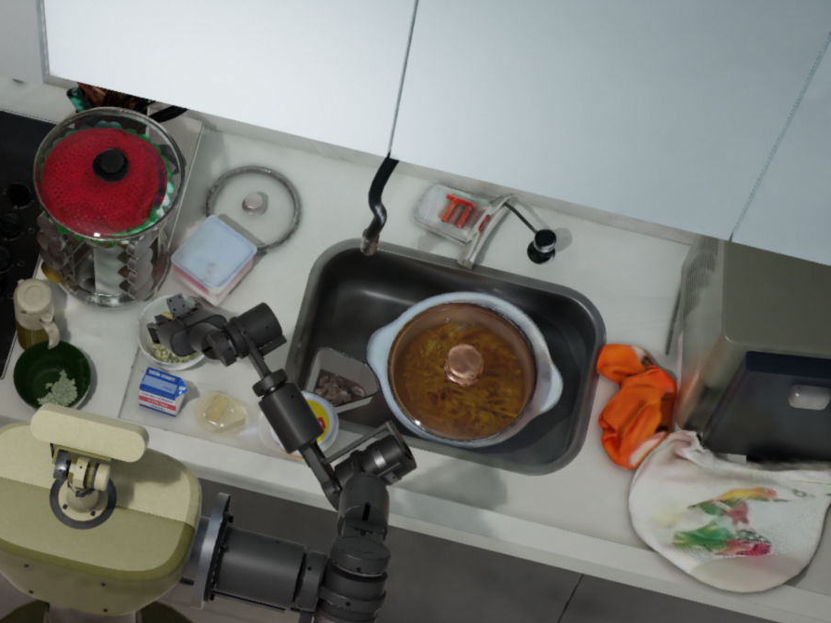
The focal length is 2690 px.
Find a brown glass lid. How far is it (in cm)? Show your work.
Location: (464, 397)
Edge pixels: (386, 372), (536, 372)
Apparent span = 536 - 386 = 150 px
Real span ≈ 25.3 cm
Distance = focal length · real span / apparent span = 2690 · 25.3 / 150 = 453.7 cm
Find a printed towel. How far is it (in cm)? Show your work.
Location: (736, 533)
Edge pixels: (630, 486), (817, 543)
Apparent span = √((817 - 630)² + (543 - 486)²) = 195 px
Real span ≈ 31.9 cm
Distance = focal length · real span / apparent span = 2690 · 31.9 / 195 = 440.1 cm
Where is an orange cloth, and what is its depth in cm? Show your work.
Location: (646, 393)
Edge pixels: (635, 346), (639, 465)
Apparent span = √((639 - 635)² + (465 - 346)²) = 119 px
Real span ≈ 20.6 cm
Distance = focal length · real span / apparent span = 2690 · 20.6 / 119 = 465.7 cm
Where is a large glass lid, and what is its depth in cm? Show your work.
Location: (78, 162)
Edge pixels: (32, 174), (185, 174)
Apparent span = 185 - 32 = 153 px
Real span ≈ 24.0 cm
Distance = focal length · real span / apparent span = 2690 · 24.0 / 153 = 422.0 cm
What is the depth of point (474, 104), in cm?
351.8
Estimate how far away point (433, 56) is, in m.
3.42
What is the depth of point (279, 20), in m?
3.43
